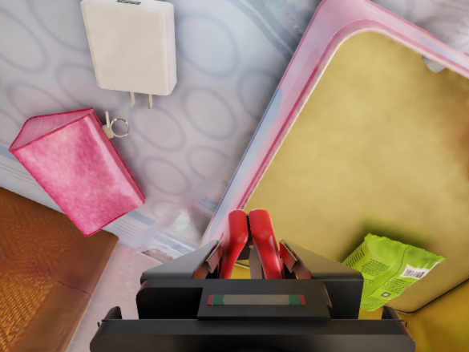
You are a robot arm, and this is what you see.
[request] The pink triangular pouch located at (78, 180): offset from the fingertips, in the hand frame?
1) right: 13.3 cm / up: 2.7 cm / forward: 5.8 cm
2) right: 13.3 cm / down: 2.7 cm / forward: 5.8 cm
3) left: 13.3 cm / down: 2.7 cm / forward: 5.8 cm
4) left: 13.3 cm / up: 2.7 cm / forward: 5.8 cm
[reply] 4
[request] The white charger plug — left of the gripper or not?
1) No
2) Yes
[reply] 2
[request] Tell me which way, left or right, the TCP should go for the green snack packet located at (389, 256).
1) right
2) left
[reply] 1
